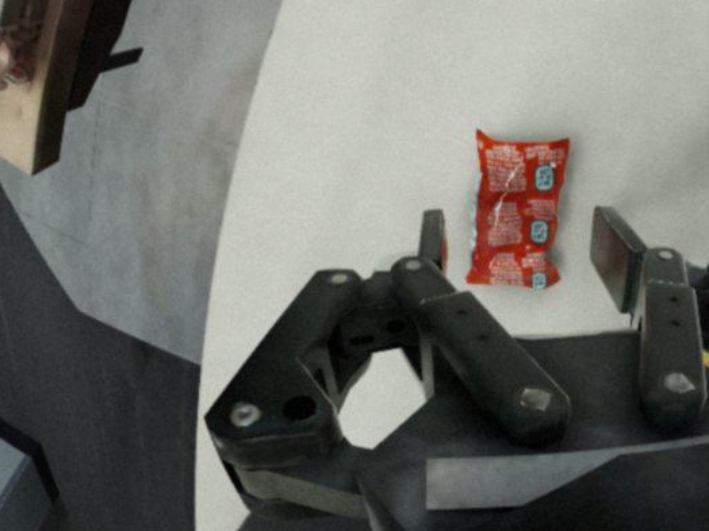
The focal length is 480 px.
[request] So how far is pixel (602, 337) from the red sauce packet at (499, 231)?
A: 25.9 in
B: 3.5 in
C: 6.9 in
D: 13.3 in
[reply] B
[request] What depth would a depth sensor at the camera report for pixel (705, 439)?
A: 1.2 in
B: 4.3 in
C: 2.3 in
[reply] C
[request] At what distance from the camera does the red sauce packet at (499, 231) appear?
A: 6.9 in
B: 10.6 in
[reply] A
